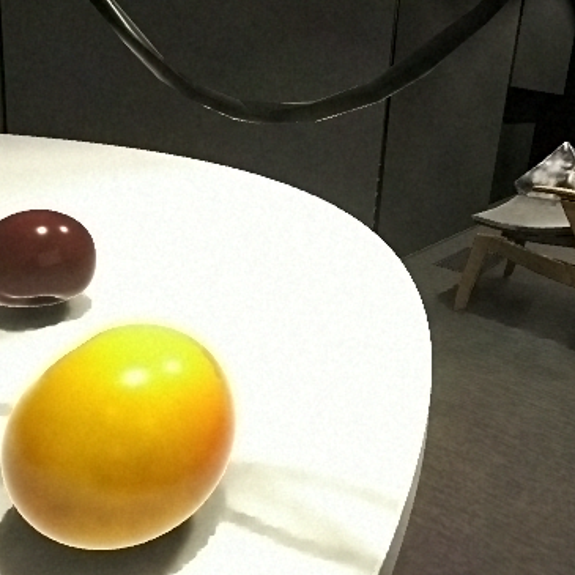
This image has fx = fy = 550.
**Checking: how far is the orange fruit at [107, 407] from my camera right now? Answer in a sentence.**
It's about 5.6 in away.

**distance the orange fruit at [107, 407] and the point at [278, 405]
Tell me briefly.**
Close to 3.9 in.

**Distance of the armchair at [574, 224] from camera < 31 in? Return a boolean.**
False

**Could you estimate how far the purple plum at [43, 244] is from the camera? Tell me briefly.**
Depth: 10.7 in.

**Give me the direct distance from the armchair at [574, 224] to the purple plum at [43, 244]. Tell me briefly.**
73.8 in or so.

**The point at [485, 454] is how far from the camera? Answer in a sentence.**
That's 55.0 in.

